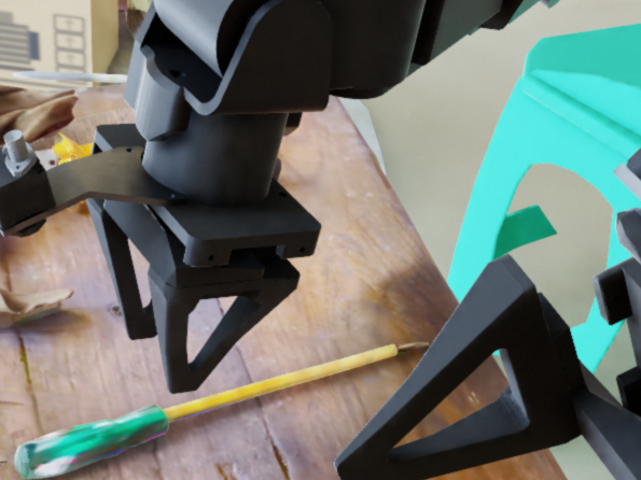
sensor-to-screwdriver at (32,453) distance (centimetres) = 65.7
the spot at pixel (483,451) camera range (centimetres) = 43.4
the spot at pixel (580,149) or the spot at pixel (417,446) in front = spot at pixel (417,446)
nearest to cam (the spot at pixel (364,84)|the spot at pixel (498,215)) = spot at pixel (364,84)
the spot at pixel (110,206) range from camera (centimetres) = 63.0
the spot at pixel (30,233) range from camera (centimetres) = 58.1
the spot at pixel (498,215) ↔ the screwdriver at (32,453) distance (centimetres) = 123.7
